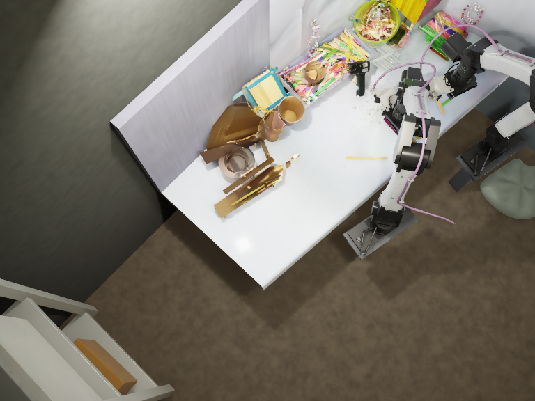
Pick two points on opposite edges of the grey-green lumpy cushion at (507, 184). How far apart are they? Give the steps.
Actual size ~ 20.7 cm
Edge pixels: (507, 162), (507, 215)
Size in pixels = 215 - 162 = 53 px
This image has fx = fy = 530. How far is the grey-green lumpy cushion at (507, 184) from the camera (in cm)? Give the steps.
Depth = focal length * actual size / size in pixels = 530 * 20.7 / 53 = 207.0 cm
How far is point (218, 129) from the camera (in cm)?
168.0
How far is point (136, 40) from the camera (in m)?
1.122
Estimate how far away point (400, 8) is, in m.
1.784
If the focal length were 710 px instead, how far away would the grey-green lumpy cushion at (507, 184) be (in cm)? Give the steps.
Depth = focal length * actual size / size in pixels = 710 * 20.7 / 53 = 277.3 cm
